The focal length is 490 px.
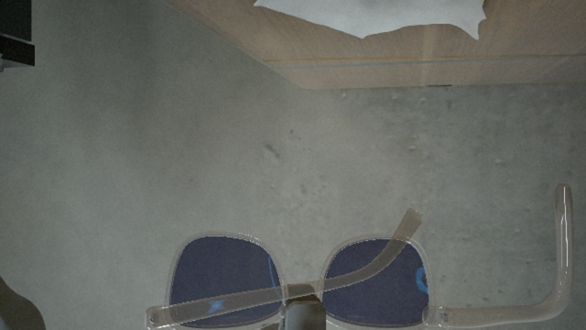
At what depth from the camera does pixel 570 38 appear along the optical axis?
0.522 m

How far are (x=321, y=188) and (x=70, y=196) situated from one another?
55.5 cm

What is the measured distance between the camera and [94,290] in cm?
104.7

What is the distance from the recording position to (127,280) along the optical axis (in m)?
1.027

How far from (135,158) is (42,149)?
0.228m

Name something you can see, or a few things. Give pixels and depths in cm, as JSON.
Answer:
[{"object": "glasses", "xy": [204, 268], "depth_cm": 23.4}]

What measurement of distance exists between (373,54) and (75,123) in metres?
0.719

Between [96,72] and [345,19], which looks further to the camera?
[96,72]

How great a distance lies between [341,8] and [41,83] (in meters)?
0.875

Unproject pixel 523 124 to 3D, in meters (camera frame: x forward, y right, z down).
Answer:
(0.831, 0.392, -0.069)

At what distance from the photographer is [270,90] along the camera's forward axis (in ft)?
3.077

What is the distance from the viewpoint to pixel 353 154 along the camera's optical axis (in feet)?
2.961

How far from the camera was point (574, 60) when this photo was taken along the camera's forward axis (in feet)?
2.077

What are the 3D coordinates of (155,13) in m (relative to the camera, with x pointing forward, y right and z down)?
(0.992, -0.281, -0.309)

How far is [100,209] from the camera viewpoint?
3.405ft

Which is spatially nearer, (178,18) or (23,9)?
(23,9)

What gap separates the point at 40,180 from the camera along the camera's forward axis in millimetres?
1072

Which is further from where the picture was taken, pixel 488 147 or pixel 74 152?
pixel 74 152
